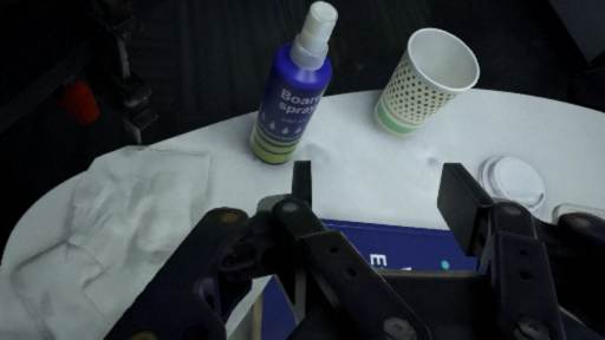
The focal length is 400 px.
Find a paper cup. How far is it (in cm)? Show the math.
Position in the image: (440, 53)
Edge pixels: (404, 136), (454, 36)
Size in pixels = √((454 − 404)² + (136 − 36)²) = 112 px
Actual size ≈ 12.8 cm
Depth = focal length × actual size ÷ size in pixels = 400 × 12.8 ÷ 112 = 45.7 cm
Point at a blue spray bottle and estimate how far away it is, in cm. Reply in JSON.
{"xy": [290, 84], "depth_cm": 32.2}
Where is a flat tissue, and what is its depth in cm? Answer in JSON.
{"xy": [38, 285], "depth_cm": 31.9}
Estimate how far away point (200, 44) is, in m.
1.438
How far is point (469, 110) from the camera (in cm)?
56.9
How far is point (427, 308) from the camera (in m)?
0.088
